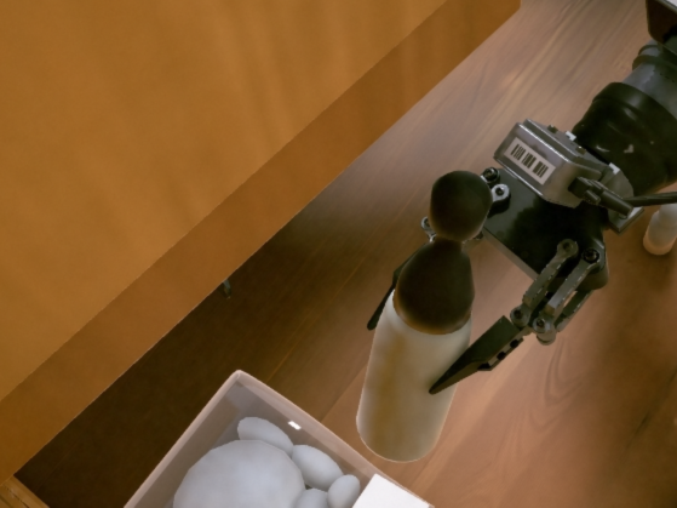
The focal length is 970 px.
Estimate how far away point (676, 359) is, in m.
0.907
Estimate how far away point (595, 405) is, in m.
0.902
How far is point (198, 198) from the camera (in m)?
0.376
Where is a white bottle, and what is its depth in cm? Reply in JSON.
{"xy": [442, 287], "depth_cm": 50.7}
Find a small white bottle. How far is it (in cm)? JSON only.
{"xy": [653, 239], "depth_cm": 93.6}
